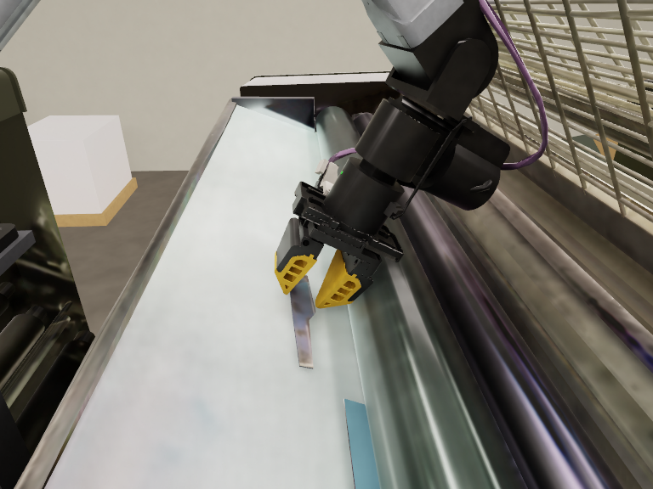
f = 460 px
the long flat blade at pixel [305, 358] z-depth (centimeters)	37.8
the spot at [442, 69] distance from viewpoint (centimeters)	33.0
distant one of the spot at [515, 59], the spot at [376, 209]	spot at [376, 209]
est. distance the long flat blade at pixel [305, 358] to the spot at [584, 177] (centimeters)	27.9
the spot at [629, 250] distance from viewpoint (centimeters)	36.6
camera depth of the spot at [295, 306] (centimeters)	43.7
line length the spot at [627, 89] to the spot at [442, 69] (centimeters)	12.1
